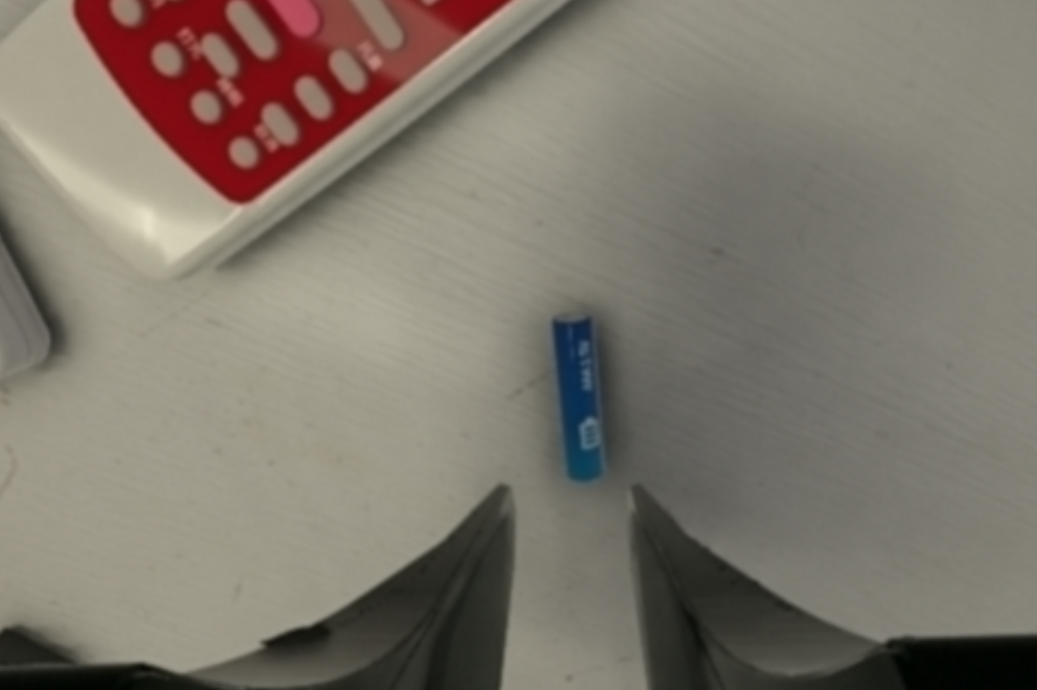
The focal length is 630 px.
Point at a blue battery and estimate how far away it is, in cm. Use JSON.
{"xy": [568, 365], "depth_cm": 15.1}
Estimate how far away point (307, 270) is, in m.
0.152
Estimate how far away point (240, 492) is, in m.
0.173
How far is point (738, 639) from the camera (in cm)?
6.3
